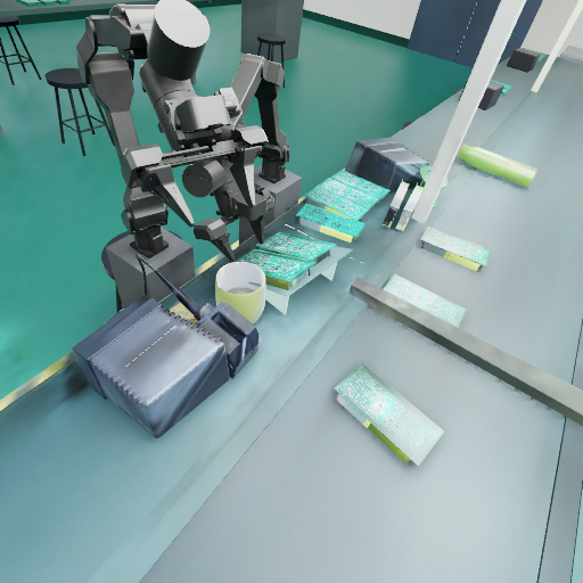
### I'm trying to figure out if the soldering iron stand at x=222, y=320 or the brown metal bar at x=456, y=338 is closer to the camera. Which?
the soldering iron stand

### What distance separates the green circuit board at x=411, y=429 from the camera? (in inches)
24.8 inches

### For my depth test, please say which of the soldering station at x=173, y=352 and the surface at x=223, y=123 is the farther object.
the soldering station at x=173, y=352

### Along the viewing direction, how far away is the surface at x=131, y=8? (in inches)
17.7 inches

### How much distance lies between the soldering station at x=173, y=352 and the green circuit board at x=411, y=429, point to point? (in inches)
16.1 inches

